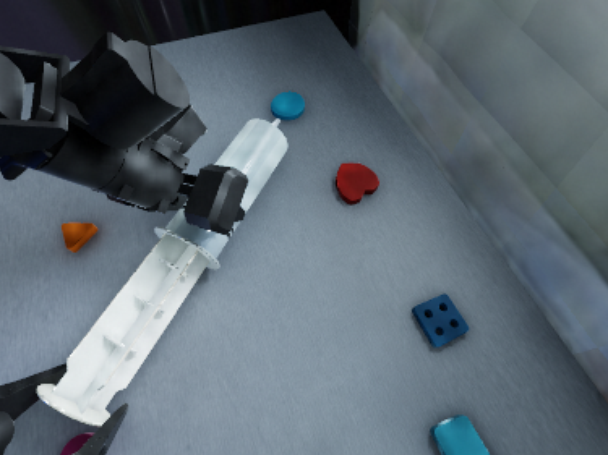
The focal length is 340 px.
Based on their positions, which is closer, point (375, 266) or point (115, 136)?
point (115, 136)

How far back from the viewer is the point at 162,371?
0.376 metres

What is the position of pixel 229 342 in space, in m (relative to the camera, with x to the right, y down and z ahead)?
(-0.084, 0.126, 0.390)

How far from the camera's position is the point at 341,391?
1.222 ft

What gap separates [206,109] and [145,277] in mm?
307

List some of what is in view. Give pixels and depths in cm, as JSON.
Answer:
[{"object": "blue block", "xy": [454, 314], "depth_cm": 39.7}, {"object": "red heart-shaped block", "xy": [365, 183], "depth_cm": 46.7}, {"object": "syringe", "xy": [146, 298], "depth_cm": 36.1}]

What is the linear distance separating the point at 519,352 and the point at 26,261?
1.960 ft

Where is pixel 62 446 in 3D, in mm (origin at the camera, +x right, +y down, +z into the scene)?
(-236, 210, 347)

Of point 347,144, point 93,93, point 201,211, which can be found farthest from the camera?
point 347,144

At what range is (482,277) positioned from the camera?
0.428 m

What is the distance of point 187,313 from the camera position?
402 mm

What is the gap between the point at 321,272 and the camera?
42.6 centimetres

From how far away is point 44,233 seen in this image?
440mm

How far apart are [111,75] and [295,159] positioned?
307mm

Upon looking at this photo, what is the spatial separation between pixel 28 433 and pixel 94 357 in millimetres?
111

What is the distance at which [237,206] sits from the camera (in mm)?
314

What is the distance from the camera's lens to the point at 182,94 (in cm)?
25.1
